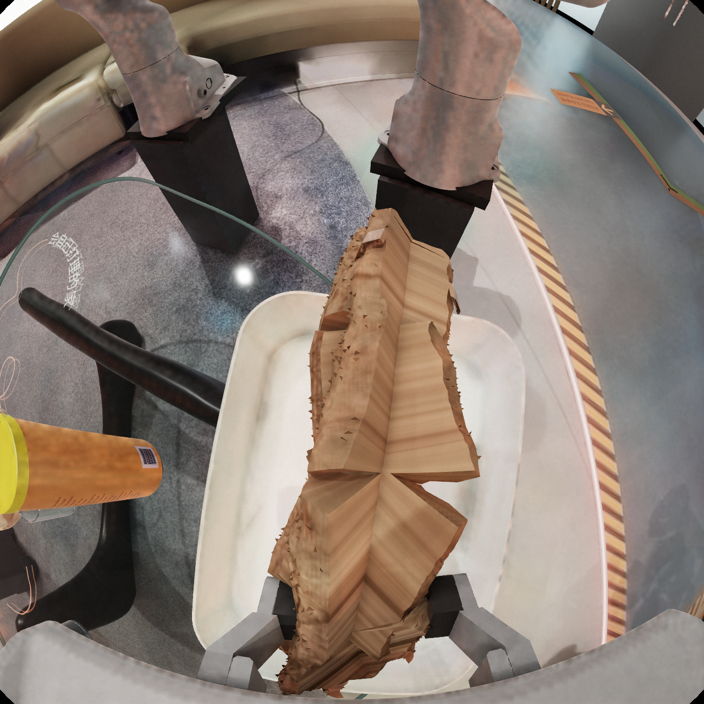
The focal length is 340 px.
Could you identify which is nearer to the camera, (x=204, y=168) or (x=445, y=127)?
(x=445, y=127)

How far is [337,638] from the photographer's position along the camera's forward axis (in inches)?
2.89

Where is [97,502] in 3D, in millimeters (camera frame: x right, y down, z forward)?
(-220, 130, 211)

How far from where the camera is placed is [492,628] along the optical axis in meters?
0.067

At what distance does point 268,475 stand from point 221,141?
634 millimetres

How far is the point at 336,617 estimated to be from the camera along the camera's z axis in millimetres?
74

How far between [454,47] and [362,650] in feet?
1.417

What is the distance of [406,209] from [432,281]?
1.258 ft

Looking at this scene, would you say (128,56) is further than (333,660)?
Yes

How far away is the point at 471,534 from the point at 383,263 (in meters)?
0.294

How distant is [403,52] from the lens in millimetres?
973

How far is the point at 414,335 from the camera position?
111mm

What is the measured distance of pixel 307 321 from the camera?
0.327 metres

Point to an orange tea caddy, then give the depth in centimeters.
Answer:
(27, 465), 12.9 centimeters

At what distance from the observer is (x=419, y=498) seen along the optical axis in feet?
0.300

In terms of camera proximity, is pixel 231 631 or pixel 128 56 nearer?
pixel 231 631

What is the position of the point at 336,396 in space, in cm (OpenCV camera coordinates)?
(-0.4, 1.2, 9.0)

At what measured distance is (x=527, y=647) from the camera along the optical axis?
0.188ft
